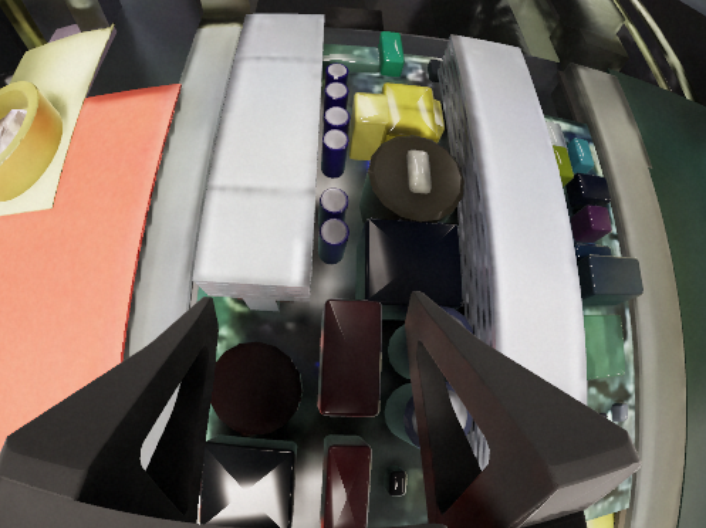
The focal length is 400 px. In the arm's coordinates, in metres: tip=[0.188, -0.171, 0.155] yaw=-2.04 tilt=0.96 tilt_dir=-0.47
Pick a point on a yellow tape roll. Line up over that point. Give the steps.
Yellow tape roll: pixel (17, 175)
Going straight down, the gripper lands at: (309, 348)
Offset right in the picture: about -0.228 m
Offset up in the picture: about 0.115 m
Picture right, in the arm's axes = (cos(yaw), sin(yaw)) = (cos(-2.04), sin(-2.04)) = (-0.452, -0.892)
Picture up, in the arm's axes = (-sin(yaw), cos(yaw)) = (0.892, -0.452)
Move = offset right * picture right + offset up * picture up = -0.228 * (-0.452, -0.892) + 0.115 * (0.892, -0.452) = (0.206, 0.151) m
Goal = tip + move = (0.188, -0.171) + (0.206, 0.151) = (0.394, -0.020) m
Length of the move = sqrt(0.206^2 + 0.151^2) = 0.255 m
Already lined up (within 0.02 m)? 0.255 >= 0.02, so no
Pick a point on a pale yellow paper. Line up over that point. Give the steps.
Pale yellow paper: pixel (70, 73)
Going straight down, the gripper lands at: (309, 348)
Offset right in the picture: about -0.230 m
Offset up in the picture: about 0.241 m
Picture right, in the arm's axes = (cos(yaw), sin(yaw)) = (cos(-2.04), sin(-2.04)) = (-0.452, -0.892)
Picture up, in the arm's axes = (-sin(yaw), cos(yaw)) = (0.892, -0.452)
Move = offset right * picture right + offset up * picture up = -0.230 * (-0.452, -0.892) + 0.241 * (0.892, -0.452) = (0.319, 0.096) m
Goal = tip + move = (0.188, -0.171) + (0.319, 0.096) = (0.507, -0.075) m
Length of the move = sqrt(0.319^2 + 0.096^2) = 0.333 m
Already lined up (within 0.02 m)? 0.333 >= 0.02, so no
